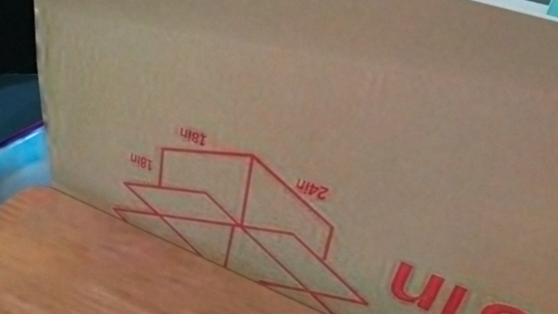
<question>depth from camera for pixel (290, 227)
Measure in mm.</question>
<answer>296 millimeters</answer>
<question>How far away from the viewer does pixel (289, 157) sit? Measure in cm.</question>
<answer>27.7 centimeters</answer>
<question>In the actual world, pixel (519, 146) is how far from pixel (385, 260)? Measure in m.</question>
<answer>0.082 meters</answer>
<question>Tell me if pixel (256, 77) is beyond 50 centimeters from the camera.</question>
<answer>No</answer>
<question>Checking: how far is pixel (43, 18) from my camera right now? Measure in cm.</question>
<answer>30.4 centimeters</answer>
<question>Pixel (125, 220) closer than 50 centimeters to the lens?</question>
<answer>Yes</answer>
